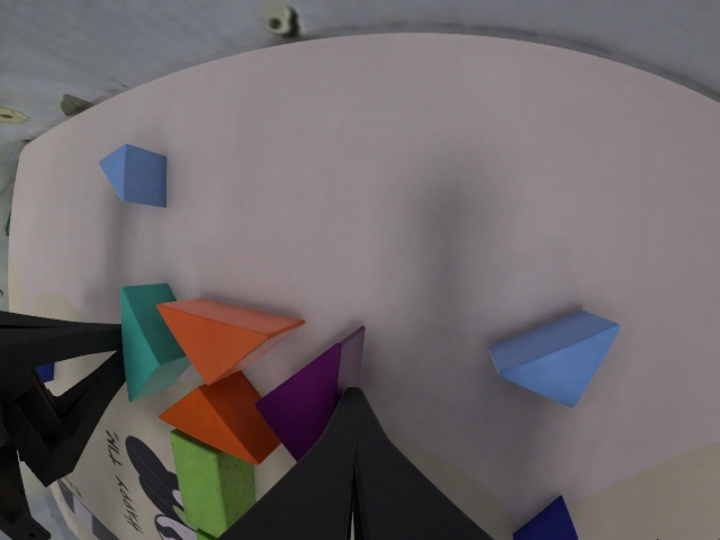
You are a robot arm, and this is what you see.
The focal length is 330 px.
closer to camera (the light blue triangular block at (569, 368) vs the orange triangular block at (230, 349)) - The light blue triangular block
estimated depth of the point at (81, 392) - 104 mm
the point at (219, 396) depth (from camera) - 109 mm
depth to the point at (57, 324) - 94 mm
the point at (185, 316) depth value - 104 mm
